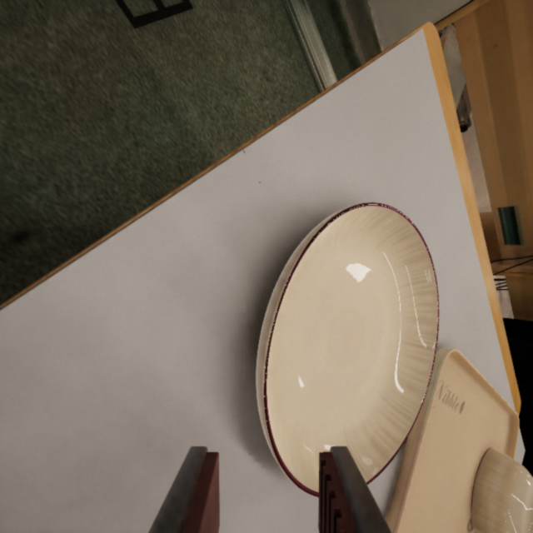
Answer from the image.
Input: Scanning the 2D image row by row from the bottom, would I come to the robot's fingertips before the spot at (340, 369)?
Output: Yes.
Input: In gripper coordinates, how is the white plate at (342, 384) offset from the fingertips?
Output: In the end effector's own frame, reaching the white plate at (342, 384) takes a move of 5.3 cm right, 3.7 cm down and 12.8 cm forward.
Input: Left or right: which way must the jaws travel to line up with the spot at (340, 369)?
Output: To reach the spot at (340, 369), the hand has to go right.
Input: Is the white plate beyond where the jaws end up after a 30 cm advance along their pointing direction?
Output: no
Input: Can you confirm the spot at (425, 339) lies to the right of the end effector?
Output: yes
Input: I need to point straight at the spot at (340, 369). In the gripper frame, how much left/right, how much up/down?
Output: To center the spot at (340, 369) on the tool axis, the gripper moves 5.1 cm right and 2.5 cm down.
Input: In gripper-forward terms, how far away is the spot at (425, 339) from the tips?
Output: Along where the gripper points, the separation between its tips and the spot at (425, 339) is 16.7 cm.
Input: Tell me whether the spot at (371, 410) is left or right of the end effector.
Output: With the gripper as reference, the spot at (371, 410) sits to the right.
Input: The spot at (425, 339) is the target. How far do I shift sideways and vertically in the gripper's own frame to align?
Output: Aligning the claw with the spot at (425, 339) in the tool frame takes 13.5 cm right and 1.7 cm down.
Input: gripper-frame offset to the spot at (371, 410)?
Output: The fingertips will meet the spot at (371, 410) after a gripper-frame move of 8.2 cm right, 6.7 cm down and 14.6 cm forward.
